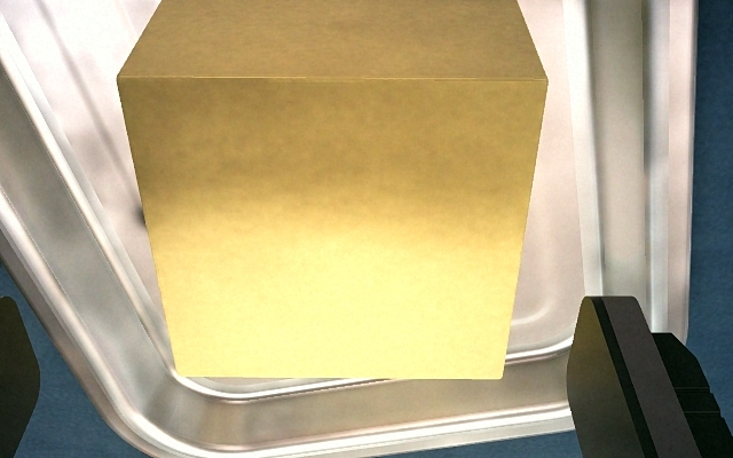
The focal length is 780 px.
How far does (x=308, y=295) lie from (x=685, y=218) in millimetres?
110

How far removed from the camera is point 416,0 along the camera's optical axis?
151 millimetres

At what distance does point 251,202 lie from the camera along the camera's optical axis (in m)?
0.139

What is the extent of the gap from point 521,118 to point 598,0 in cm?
7.4

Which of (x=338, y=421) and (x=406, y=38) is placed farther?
(x=338, y=421)

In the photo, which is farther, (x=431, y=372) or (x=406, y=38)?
(x=431, y=372)

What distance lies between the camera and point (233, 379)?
0.270 meters

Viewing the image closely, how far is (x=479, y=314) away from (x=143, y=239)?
0.393 ft

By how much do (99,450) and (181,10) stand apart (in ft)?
0.678

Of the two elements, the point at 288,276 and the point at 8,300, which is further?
the point at 288,276

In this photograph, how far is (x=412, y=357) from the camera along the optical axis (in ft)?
0.531

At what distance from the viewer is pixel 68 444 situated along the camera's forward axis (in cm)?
29.5

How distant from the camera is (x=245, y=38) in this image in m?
0.136

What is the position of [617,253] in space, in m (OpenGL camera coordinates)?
(0.073, -0.007, -0.228)

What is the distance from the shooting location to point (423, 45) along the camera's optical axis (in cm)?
13.4

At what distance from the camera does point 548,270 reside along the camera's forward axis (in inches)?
9.43

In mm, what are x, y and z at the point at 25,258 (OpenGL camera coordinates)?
(-94, -8, -216)
